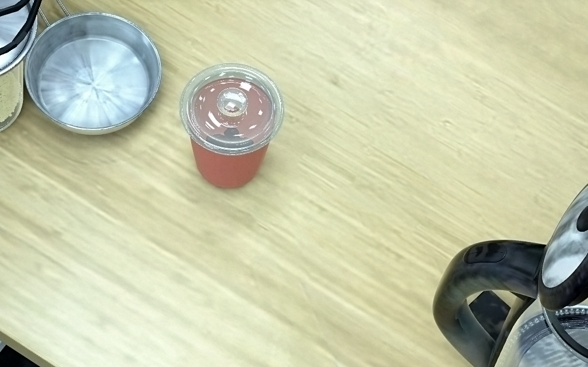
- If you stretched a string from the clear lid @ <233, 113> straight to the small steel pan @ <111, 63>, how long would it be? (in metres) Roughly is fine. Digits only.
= 0.2
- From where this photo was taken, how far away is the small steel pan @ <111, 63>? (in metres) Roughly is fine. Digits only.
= 2.1
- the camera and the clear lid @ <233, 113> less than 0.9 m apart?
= no
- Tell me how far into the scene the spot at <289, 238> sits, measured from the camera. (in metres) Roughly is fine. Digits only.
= 2.1
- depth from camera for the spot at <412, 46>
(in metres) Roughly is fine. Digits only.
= 2.2
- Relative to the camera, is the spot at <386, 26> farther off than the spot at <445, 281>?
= yes
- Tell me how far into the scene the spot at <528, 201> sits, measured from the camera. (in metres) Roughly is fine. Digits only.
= 2.1
